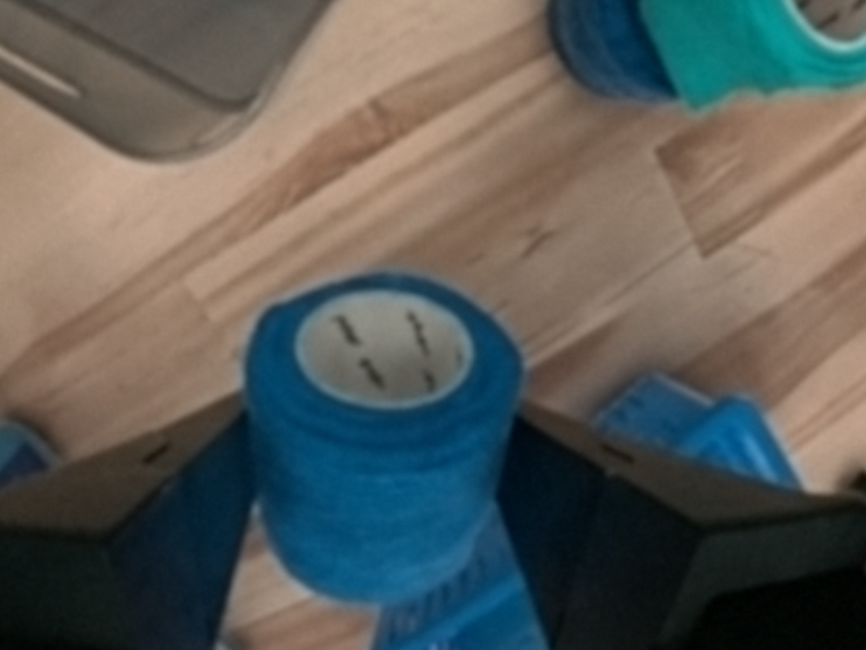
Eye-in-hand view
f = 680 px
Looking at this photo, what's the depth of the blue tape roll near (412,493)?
4 in.
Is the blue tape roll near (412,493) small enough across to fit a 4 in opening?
Yes.
